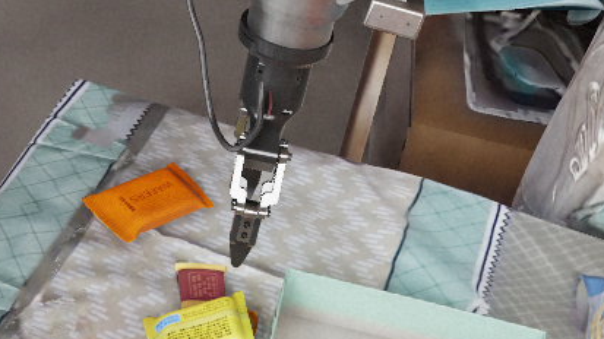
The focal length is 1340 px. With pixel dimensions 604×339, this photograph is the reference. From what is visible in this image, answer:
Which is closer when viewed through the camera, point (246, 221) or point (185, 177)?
point (246, 221)

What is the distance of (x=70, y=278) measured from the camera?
44.46 inches

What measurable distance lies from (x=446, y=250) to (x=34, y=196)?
382 millimetres

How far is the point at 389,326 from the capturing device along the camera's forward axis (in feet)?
3.724

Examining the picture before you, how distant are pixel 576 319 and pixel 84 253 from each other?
44.6 cm

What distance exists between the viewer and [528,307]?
47.50 inches

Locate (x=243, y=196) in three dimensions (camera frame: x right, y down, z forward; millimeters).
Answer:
(-43, 20, 993)

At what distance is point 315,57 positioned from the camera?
961 millimetres

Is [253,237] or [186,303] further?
[186,303]

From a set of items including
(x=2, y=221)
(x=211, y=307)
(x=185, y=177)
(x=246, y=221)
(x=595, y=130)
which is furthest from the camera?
(x=595, y=130)

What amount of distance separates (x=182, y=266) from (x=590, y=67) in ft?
1.585

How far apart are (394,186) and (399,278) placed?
0.453ft

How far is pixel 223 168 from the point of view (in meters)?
1.286

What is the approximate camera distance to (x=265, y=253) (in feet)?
3.943

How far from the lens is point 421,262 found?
4.014ft

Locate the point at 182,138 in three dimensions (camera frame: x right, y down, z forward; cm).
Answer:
(-11.7, -3.1, 131.1)

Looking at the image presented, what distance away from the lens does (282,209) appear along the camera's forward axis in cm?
125.5

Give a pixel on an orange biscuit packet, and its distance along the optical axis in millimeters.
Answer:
(174,202), 1201 millimeters
